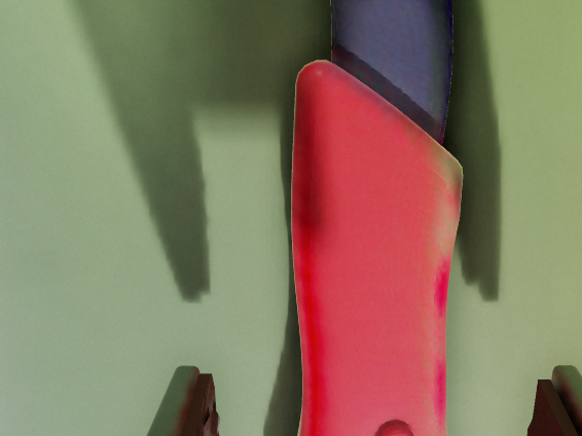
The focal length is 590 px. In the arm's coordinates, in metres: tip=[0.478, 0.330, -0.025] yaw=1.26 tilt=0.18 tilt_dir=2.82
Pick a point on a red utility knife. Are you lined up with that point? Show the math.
Red utility knife: pixel (372, 317)
Going straight down, the gripper lands at: (370, 403)
Gap right in the image ≈ 0.000 m
Gap up in the image ≈ 0.016 m
Image right, in the arm's axes = (cos(yaw), sin(yaw)) = (cos(1.26), sin(1.26)) = (0.306, 0.952)
Image up, in the arm's axes = (-sin(yaw), cos(yaw)) = (-0.952, 0.306)
Move = gap right · image right + gap up · image up = 0.000 · (0.306, 0.952) + 0.016 · (-0.952, 0.306) = (-0.015, 0.005) m
New position = tip + move = (0.478, 0.330) + (-0.015, 0.005) = (0.463, 0.335) m
Length of the move = √((-0.015)² + 0.005²) = 0.016 m
Lined up (within 0.02 m)? 0.016 < 0.02, so yes
